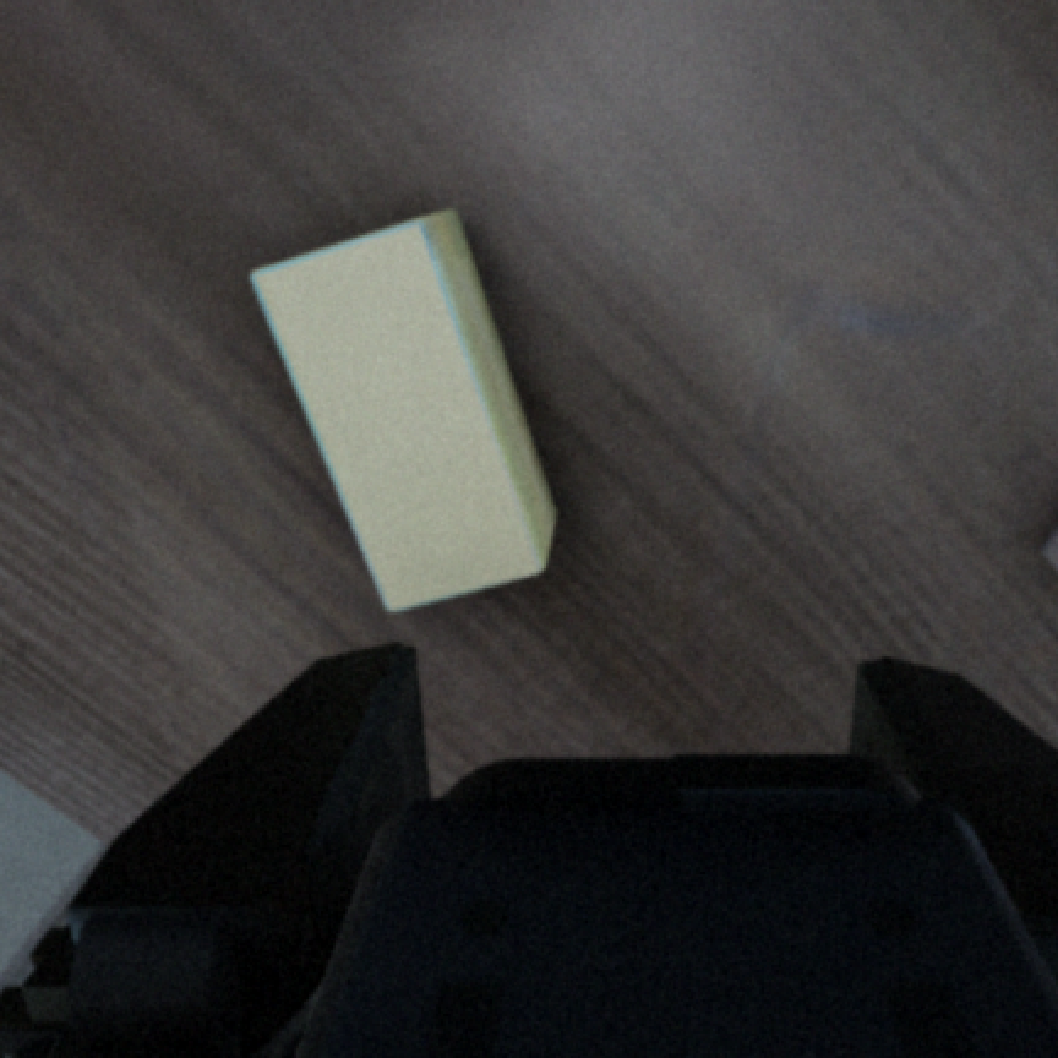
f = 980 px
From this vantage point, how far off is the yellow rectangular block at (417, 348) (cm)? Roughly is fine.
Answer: 15
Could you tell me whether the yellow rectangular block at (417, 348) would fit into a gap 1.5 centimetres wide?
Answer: nope
